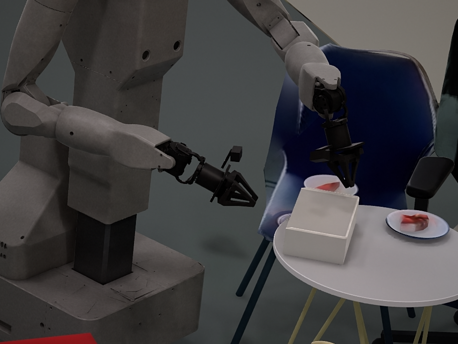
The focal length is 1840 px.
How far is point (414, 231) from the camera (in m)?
4.563
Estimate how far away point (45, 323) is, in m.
4.901
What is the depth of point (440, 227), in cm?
459.9
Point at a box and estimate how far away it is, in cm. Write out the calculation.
Pixel: (307, 236)
Edges: (285, 218), (353, 230)
Size in the image = √((353 - 285)² + (230 - 218)²) = 69 px
Real size ≈ 16.8 cm
Depth = focal length · real size / size in the image = 1840 · 16.8 / 69 = 448.0 cm
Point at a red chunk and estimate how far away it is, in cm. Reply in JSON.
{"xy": [417, 224], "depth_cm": 455.7}
